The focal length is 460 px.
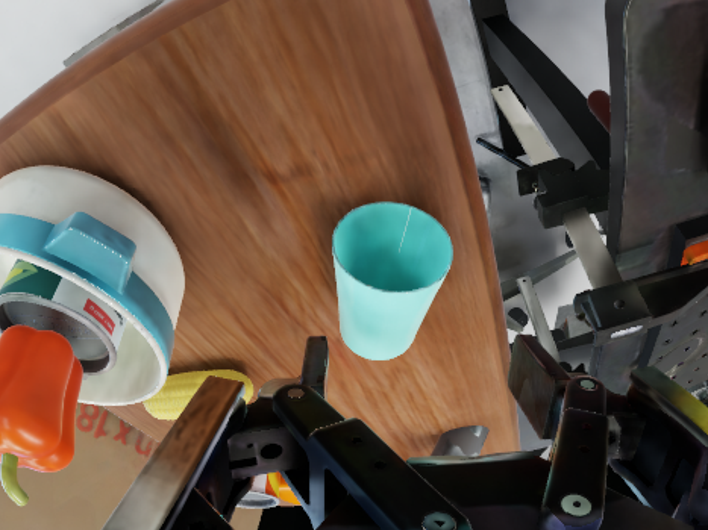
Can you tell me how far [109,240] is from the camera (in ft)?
0.467

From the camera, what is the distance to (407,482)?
7.8 centimetres

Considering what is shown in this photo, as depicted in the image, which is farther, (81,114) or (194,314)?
(194,314)

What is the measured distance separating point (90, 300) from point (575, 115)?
0.519 m

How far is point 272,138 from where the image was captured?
175 millimetres

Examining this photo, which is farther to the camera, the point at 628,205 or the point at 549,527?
the point at 628,205

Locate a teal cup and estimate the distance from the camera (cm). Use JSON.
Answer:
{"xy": [373, 247], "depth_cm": 21.8}

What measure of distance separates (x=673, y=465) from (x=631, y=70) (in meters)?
0.148

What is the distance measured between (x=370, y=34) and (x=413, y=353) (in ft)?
0.666

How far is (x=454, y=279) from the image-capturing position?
240 mm

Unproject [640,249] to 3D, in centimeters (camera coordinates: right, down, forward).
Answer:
(16.4, -0.9, 23.1)

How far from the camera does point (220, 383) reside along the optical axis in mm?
113

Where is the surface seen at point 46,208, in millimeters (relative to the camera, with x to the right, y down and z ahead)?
(-119, -22, 152)

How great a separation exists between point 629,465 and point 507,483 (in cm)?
5.9

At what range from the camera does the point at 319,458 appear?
9.3cm

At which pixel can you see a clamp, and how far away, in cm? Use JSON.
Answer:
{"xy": [561, 191], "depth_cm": 27.3}

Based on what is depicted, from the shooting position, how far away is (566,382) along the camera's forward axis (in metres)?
0.126

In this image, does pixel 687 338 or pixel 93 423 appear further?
pixel 93 423

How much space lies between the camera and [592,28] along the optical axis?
0.803 m
